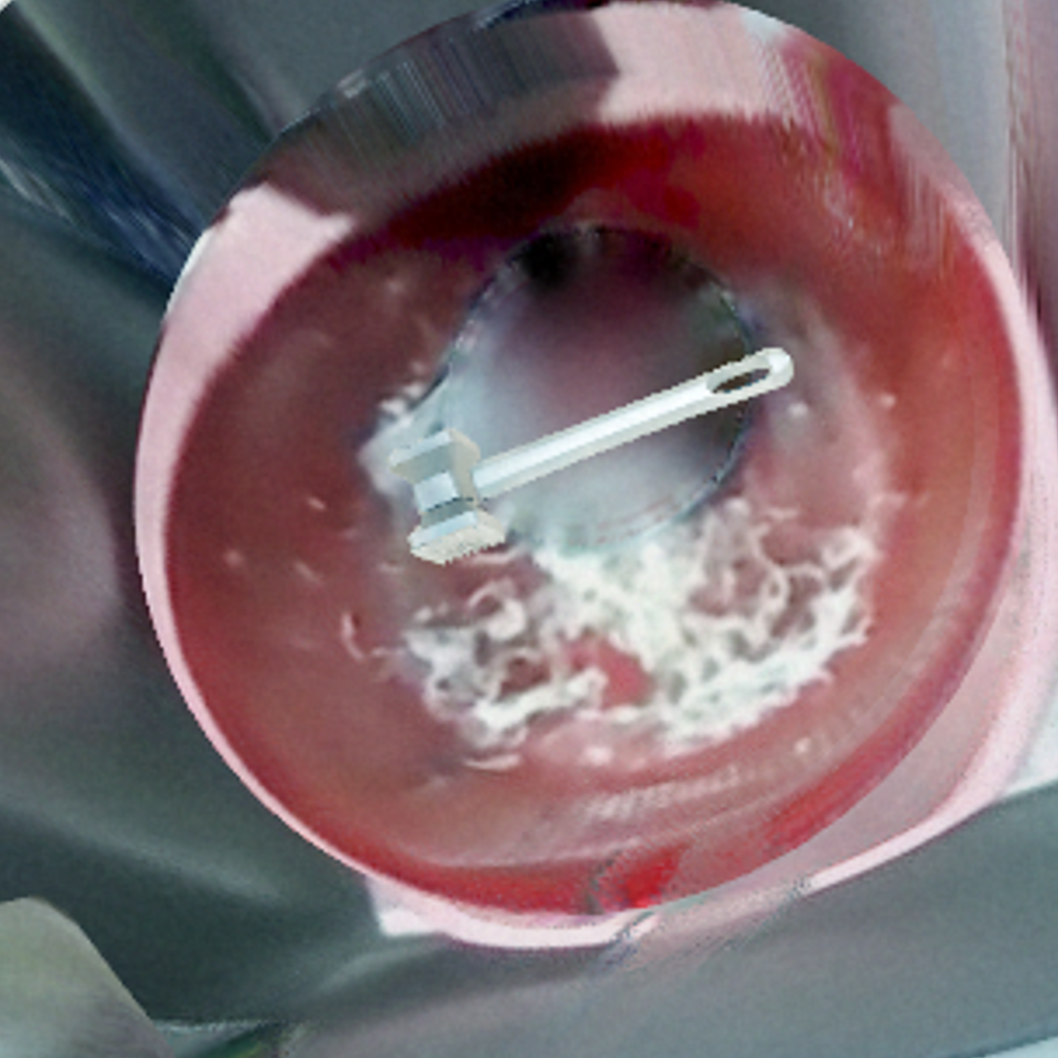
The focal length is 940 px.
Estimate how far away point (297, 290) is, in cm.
52.4
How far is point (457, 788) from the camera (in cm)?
47.4
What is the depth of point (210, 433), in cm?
50.7
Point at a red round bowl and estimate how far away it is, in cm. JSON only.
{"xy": [753, 541], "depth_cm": 49.2}
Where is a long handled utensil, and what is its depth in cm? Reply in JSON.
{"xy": [454, 527], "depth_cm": 50.7}
